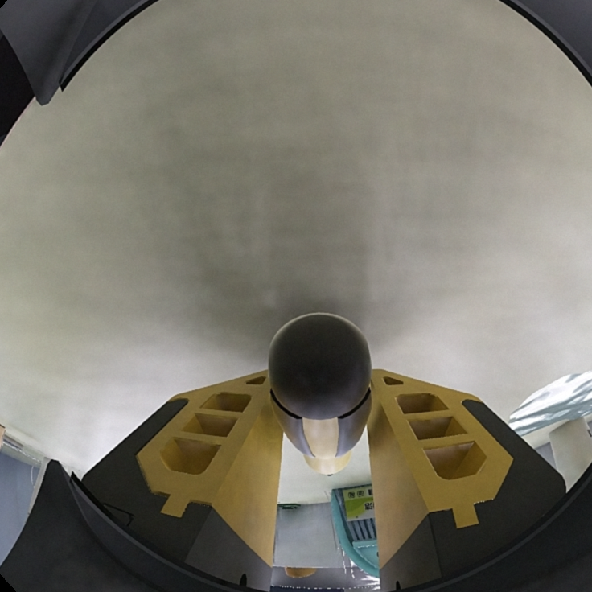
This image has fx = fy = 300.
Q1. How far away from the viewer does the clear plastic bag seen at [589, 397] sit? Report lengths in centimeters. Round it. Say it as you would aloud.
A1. Sixteen centimetres

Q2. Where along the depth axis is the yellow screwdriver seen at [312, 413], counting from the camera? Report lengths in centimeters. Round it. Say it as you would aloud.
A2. Six centimetres

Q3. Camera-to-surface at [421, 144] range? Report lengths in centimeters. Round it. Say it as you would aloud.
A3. Five centimetres

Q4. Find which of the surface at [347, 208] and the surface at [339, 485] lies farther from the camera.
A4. The surface at [339, 485]

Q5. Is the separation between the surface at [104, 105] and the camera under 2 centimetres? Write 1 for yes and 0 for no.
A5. 0

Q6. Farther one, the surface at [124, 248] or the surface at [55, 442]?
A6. The surface at [55, 442]

